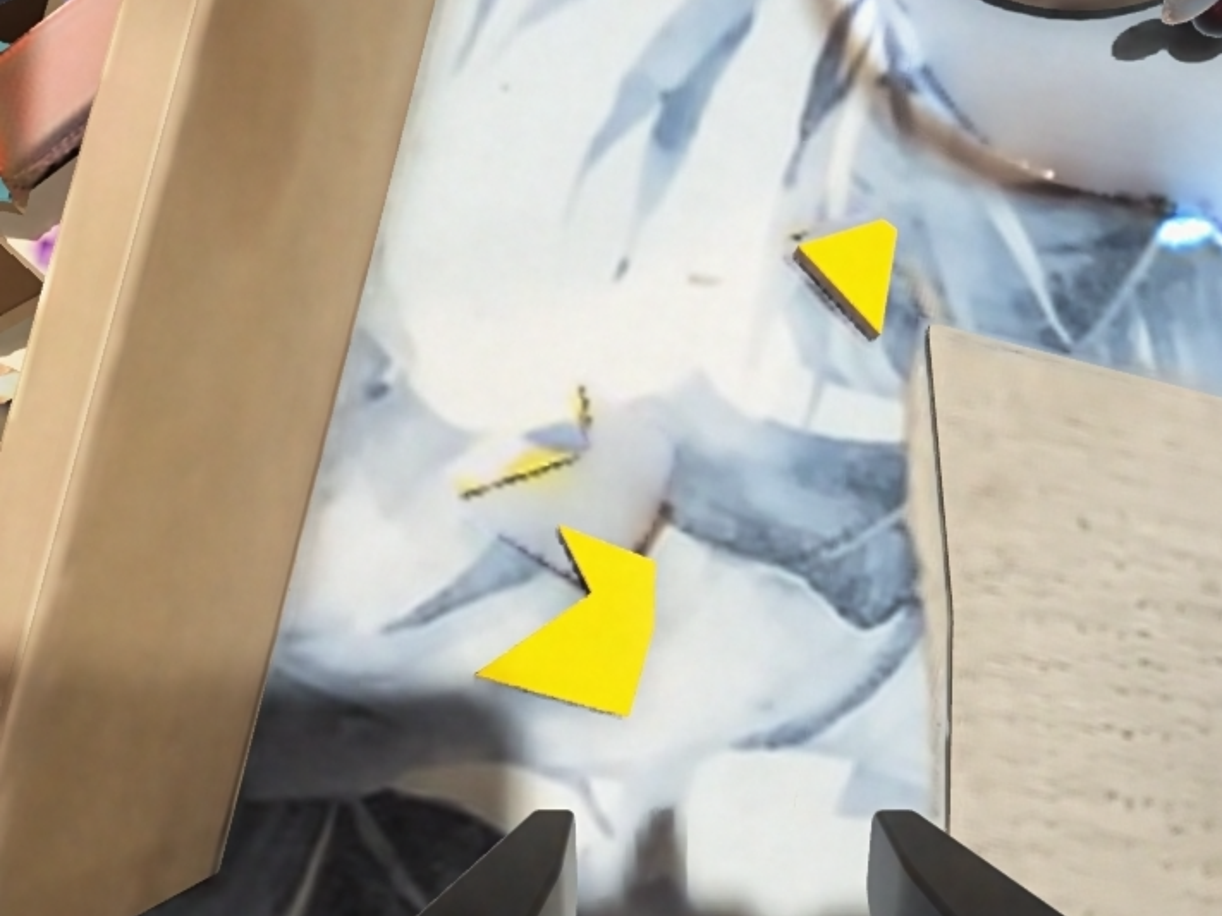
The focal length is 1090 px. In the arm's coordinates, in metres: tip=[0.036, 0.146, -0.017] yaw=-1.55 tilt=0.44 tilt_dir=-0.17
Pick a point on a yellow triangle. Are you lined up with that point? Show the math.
Yellow triangle: pixel (844, 255)
Spot straight below the gripper: (655, 784)
Gap right in the image ~ 0.034 m
Gap up in the image ~ 0.096 m
Image right, in the arm's axes = (cos(yaw), sin(yaw)) = (cos(-1.55), sin(-1.55)) = (0.021, -1.000)
Image up, in the arm's axes = (-sin(yaw), cos(yaw)) = (1.000, 0.021)
Move = gap right * image right + gap up * image up = 0.034 * (0.021, -1.000) + 0.096 * (1.000, 0.021) = (0.097, -0.032) m
Goal = tip + move = (0.036, 0.146) + (0.097, -0.032) = (0.133, 0.114) m
Distance to move = sqrt(0.097**2 + (-0.032)**2) = 0.102 m
Lined up (within 0.02 m)? 0.102 >= 0.02, so no
